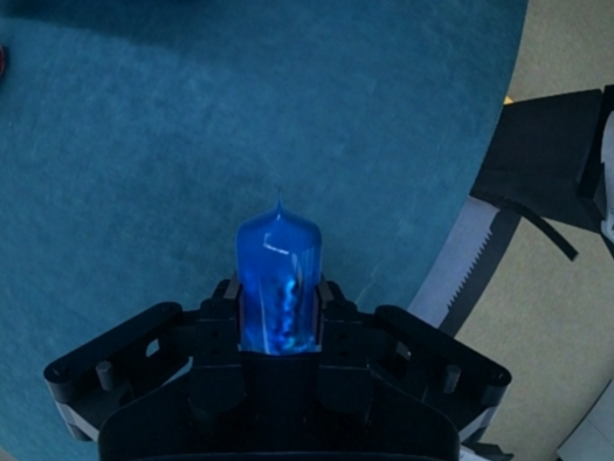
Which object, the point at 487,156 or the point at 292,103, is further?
the point at 487,156

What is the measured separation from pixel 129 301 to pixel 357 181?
212 millimetres

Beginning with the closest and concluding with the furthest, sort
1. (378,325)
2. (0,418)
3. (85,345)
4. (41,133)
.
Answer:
(85,345), (378,325), (41,133), (0,418)

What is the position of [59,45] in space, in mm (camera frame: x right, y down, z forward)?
(-216, -166, 166)

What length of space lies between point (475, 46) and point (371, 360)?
262mm

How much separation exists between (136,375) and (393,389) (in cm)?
7.7

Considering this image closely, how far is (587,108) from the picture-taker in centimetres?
24.2

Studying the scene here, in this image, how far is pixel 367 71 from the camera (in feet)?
0.663

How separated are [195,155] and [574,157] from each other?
401mm

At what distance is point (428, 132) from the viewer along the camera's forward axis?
8.52 inches

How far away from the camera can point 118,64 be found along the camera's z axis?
7.11 inches

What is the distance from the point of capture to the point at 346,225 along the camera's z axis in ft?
0.742

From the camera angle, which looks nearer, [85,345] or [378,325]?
[85,345]

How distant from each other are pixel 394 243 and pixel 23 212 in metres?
0.338

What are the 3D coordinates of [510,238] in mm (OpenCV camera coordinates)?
(691, 25, 867)

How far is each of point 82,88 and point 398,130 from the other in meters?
0.258

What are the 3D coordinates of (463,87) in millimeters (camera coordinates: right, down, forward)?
(133, -118, 210)

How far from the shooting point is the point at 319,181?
217 millimetres

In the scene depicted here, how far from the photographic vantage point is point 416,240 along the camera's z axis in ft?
0.769

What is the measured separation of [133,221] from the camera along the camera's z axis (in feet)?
0.688

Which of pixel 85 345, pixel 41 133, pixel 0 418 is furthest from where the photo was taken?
pixel 0 418

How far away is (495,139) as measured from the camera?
42.2 cm

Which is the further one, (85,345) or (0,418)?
(0,418)
